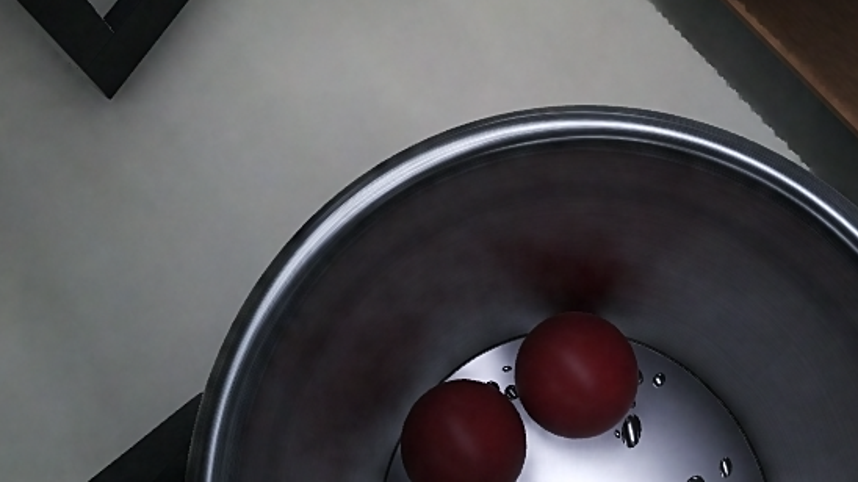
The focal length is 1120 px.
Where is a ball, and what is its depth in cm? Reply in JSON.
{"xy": [555, 366], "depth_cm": 14.6}
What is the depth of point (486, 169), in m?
0.11
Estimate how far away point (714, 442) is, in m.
0.16
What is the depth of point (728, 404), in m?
0.16
